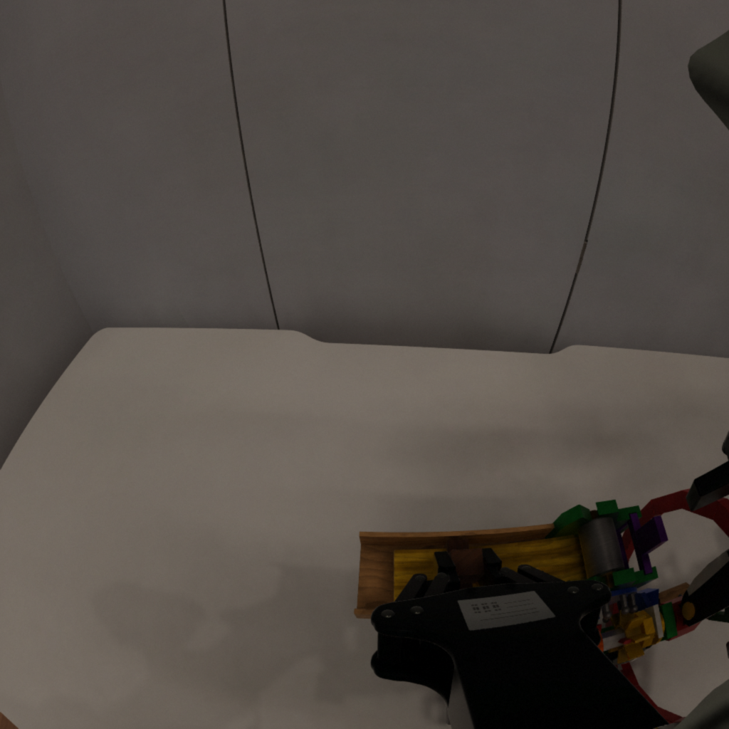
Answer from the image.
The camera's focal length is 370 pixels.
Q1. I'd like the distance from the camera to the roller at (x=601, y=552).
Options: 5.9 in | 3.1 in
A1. 5.9 in

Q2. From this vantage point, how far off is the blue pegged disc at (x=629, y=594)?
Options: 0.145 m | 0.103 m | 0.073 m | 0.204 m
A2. 0.145 m

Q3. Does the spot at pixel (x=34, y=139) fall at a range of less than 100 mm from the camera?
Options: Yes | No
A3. No

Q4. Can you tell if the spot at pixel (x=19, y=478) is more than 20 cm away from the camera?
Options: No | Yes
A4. Yes

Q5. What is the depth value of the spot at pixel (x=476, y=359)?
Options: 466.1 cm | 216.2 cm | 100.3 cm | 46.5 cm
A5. 46.5 cm

